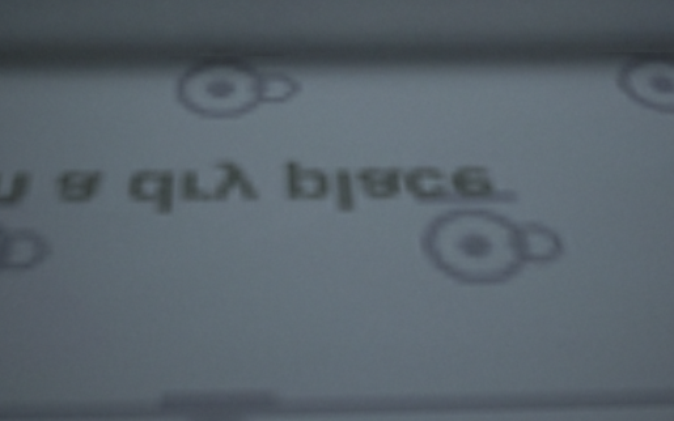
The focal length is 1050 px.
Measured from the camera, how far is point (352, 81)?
90 millimetres

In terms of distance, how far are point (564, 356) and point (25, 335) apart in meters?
0.037

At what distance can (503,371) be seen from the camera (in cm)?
7.0

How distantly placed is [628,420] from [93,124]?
4.8 centimetres

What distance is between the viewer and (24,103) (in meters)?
0.088

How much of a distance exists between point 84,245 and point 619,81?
0.047 m

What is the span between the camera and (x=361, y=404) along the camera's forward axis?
0.224ft

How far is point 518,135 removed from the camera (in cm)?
8.6

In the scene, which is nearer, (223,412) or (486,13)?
(223,412)

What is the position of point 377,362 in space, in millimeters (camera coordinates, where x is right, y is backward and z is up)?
(3, -71, -10)

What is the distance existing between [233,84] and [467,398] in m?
0.036

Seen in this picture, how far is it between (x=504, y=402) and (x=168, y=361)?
0.075ft

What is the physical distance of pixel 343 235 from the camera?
7.8cm

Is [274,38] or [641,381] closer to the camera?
[641,381]

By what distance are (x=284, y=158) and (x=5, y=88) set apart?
0.083ft

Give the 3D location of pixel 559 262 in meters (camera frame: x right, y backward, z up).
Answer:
(0.016, -0.077, -0.004)

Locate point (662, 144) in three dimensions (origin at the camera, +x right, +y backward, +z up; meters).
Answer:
(0.027, -0.085, 0.005)

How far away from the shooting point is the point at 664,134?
86 mm

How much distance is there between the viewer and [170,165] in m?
0.083

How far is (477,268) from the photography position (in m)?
0.076

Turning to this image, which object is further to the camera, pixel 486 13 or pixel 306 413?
pixel 486 13
